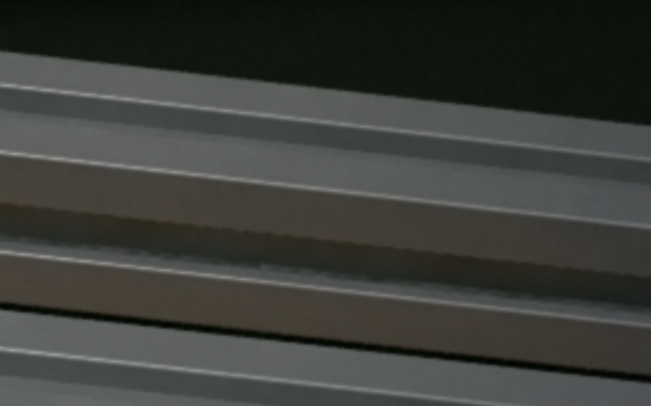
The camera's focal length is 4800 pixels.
Q: Ranking the surface at [412, 23] and the surface at [90, 370] by distance from the camera, which comes out farther?
A: The surface at [412, 23].
Q: For this image, is the surface at [90, 174] less than 43 centimeters away from the camera? Answer yes or no.
A: No.
Q: What is the depth value of the surface at [87, 131]? Round it.
A: 78 centimeters.
Q: What depth would a depth sensor at the camera report for the surface at [325, 384]? Round it.
A: 73 centimeters.
